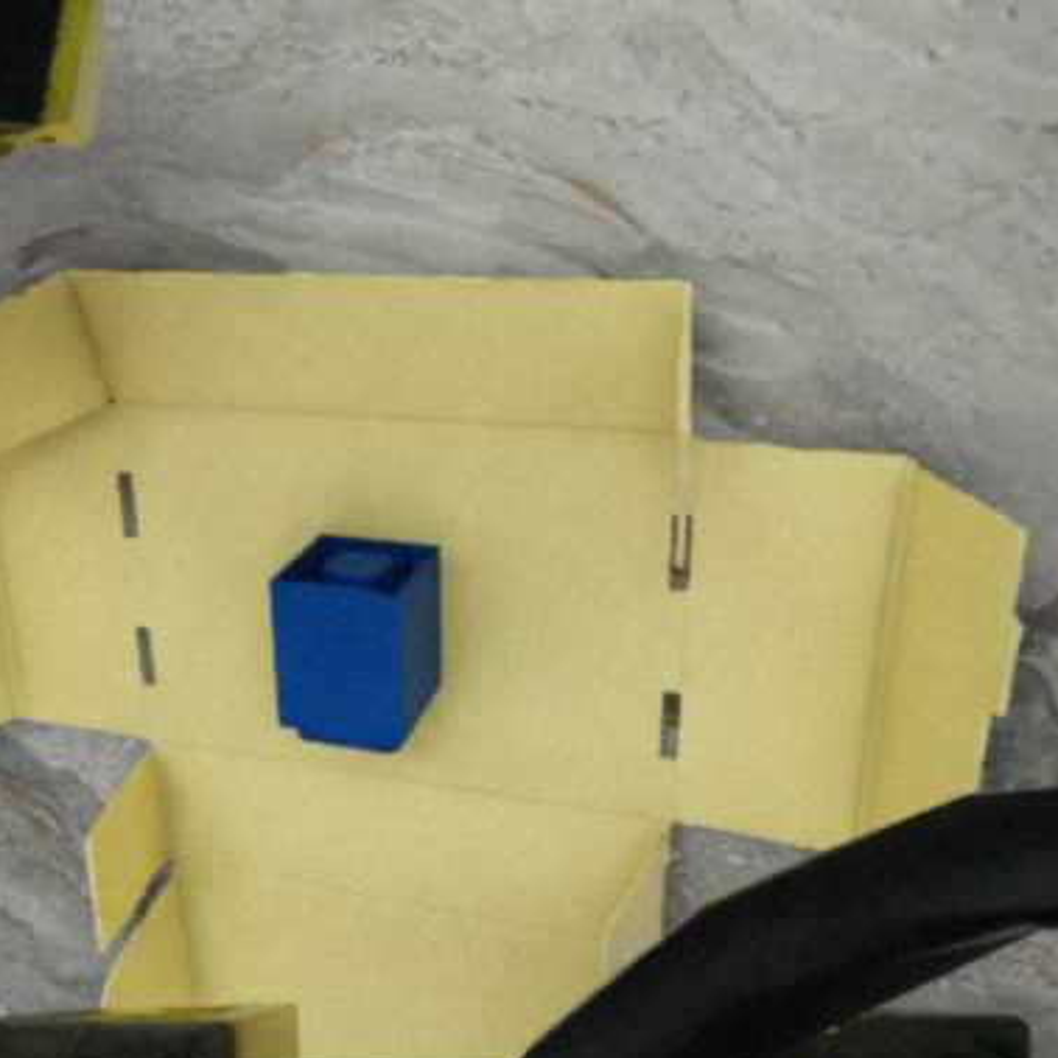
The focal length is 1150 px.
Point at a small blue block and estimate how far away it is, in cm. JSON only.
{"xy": [354, 695], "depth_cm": 26.7}
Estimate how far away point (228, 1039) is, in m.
0.107
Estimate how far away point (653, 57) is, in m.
0.230
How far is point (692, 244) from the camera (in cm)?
24.0
